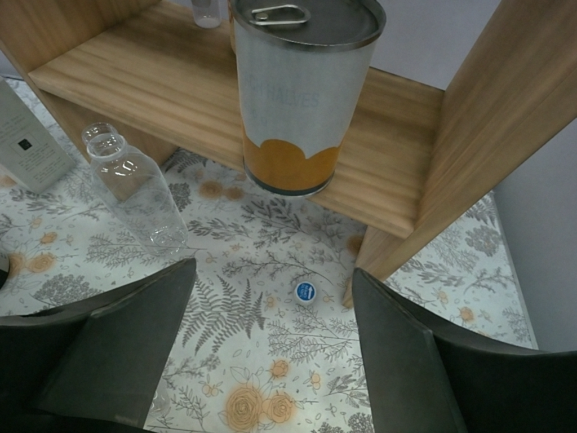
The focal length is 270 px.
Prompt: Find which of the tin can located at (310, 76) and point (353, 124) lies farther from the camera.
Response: Point (353, 124).

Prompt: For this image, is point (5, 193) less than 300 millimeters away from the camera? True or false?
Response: False.

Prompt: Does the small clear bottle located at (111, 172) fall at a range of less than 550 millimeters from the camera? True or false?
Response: True.

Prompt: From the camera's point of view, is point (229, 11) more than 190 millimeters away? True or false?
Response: True.

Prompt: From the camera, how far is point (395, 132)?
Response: 256 millimeters.

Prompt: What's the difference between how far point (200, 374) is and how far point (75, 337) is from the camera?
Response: 255 millimeters.

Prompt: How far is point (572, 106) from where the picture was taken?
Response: 105 millimeters.

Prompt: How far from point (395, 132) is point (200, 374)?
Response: 343 millimeters.

